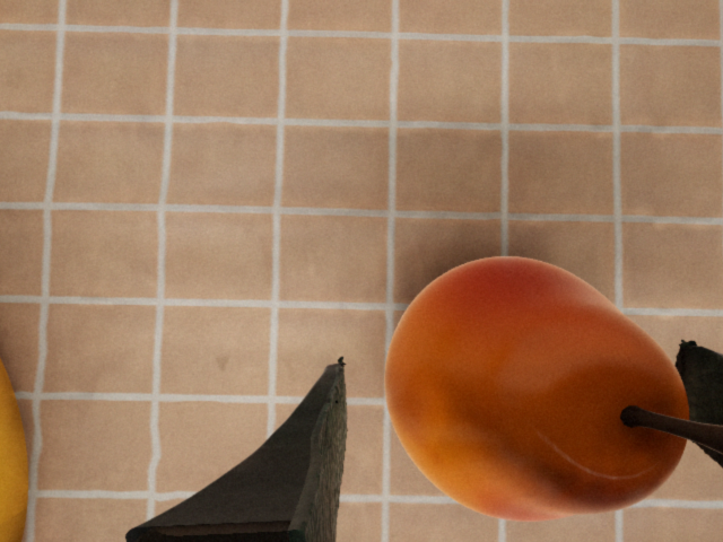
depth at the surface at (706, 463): 16.0 cm.
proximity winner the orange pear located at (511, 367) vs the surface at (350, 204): The orange pear located at (511, 367).
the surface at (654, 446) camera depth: 7.5 cm.
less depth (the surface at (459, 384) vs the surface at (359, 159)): The surface at (459, 384).
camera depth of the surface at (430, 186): 16.5 cm.
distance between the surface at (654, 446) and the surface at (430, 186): 11.7 cm.
